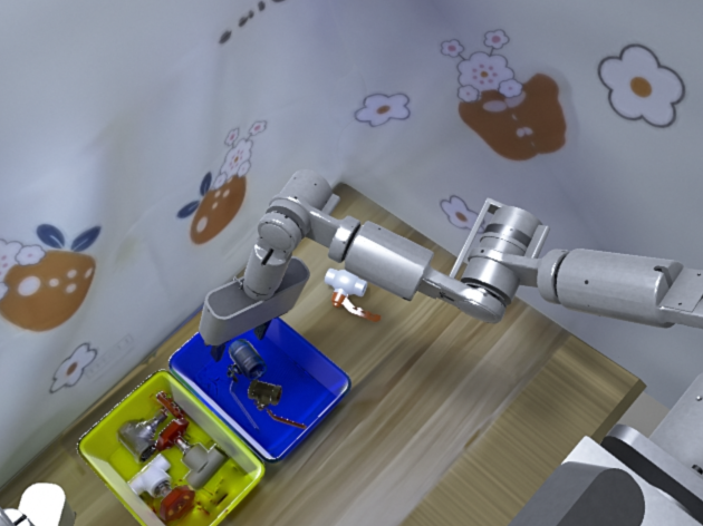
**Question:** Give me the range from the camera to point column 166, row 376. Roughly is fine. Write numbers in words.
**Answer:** One hundred twenty-four centimetres.

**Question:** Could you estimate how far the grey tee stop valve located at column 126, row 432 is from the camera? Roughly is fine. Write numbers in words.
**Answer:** One hundred twenty-two centimetres.

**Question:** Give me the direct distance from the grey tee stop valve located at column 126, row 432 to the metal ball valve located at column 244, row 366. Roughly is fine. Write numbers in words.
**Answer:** Twenty-one centimetres.

